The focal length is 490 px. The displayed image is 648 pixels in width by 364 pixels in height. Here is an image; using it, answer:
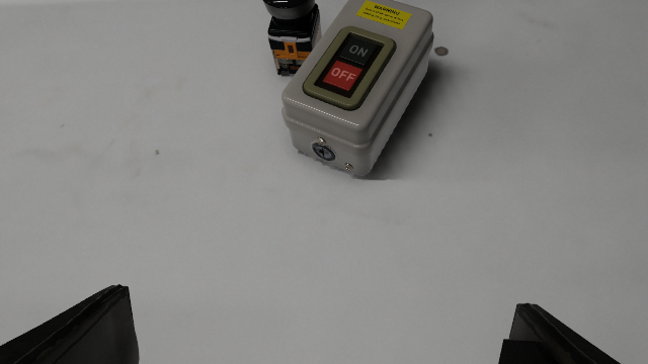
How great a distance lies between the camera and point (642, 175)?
279mm

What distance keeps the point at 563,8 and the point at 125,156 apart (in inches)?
12.55

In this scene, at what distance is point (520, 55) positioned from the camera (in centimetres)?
32.9

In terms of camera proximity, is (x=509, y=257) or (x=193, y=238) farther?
(x=193, y=238)

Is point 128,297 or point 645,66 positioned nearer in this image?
point 128,297

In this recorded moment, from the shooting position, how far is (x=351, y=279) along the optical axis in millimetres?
264

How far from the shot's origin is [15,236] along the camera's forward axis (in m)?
0.294

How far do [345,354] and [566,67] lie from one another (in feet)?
0.763

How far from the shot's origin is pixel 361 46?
0.889 feet

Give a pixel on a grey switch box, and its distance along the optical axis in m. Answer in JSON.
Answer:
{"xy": [352, 130], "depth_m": 0.251}

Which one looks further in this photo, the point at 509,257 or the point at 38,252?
the point at 38,252

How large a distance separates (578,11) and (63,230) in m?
0.371

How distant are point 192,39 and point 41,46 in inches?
4.71

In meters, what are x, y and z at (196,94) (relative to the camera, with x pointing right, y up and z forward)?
(-0.088, 0.060, 0.336)

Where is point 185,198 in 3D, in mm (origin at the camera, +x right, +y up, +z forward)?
(-84, -10, 297)

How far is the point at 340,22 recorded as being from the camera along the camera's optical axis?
0.932 ft

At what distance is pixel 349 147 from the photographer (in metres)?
0.262

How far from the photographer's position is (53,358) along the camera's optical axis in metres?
0.079
